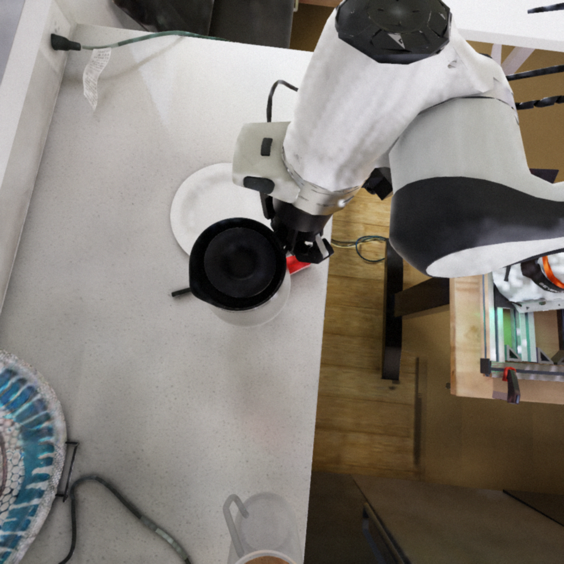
Prompt: Can you measure point [422, 473] to the black power cord at pixel [74, 519] in cm?
Response: ~139.0 centimeters

Prompt: need distance point [524, 178] to point [353, 301]
Use cm.
Response: ~143.2 centimeters

Prompt: How much depth separates the black power cord at pixel [74, 519] from point [344, 354] in cm?
Response: ~99.5 centimeters

Prompt: How far does point [524, 178] lie from the point of view of this shot in cm?
Response: ~23.1 centimeters

Prompt: Tell me the distance from the viewpoint to point [353, 301]. Use cm.
Response: ~164.3 centimeters

Prompt: What distance separates point [11, 85] from the camera in cm?
Response: ~21.3 centimeters

